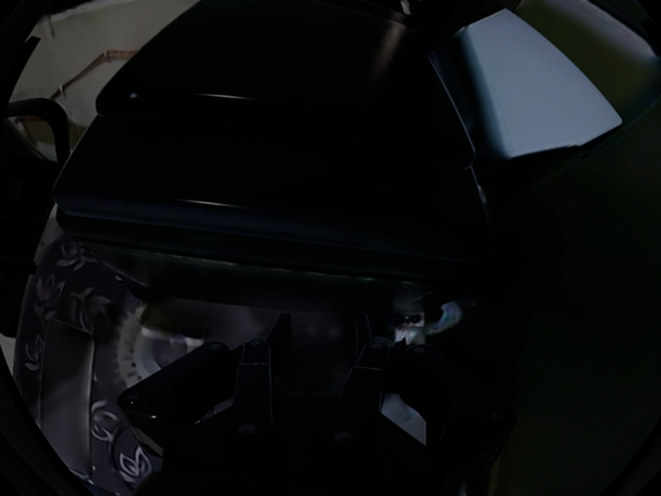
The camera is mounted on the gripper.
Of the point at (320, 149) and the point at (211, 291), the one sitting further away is the point at (211, 291).
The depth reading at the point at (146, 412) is 6.4 cm.
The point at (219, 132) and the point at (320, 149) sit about 5.4 cm from each other.
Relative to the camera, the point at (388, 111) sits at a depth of 13.8 cm.
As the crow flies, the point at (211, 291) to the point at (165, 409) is 13.5 cm.
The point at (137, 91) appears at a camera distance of 10.5 cm.
